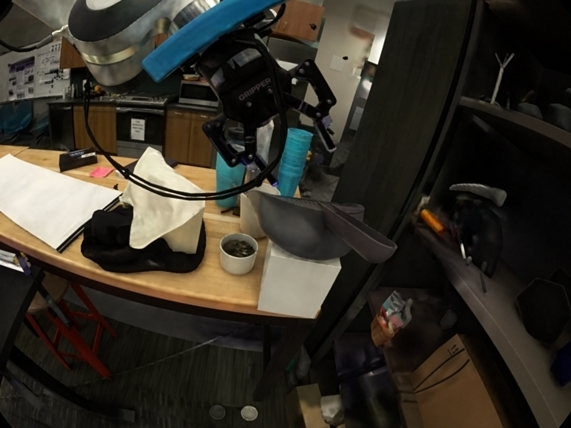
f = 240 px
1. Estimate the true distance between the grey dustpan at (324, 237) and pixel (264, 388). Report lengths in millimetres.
Roughly 914 mm.
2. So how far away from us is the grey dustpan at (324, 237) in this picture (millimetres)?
Its depth is about 337 mm.
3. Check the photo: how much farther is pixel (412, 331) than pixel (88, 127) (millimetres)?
Something like 505 mm.
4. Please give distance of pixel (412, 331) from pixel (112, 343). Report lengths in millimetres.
Somewhere around 1575 mm.
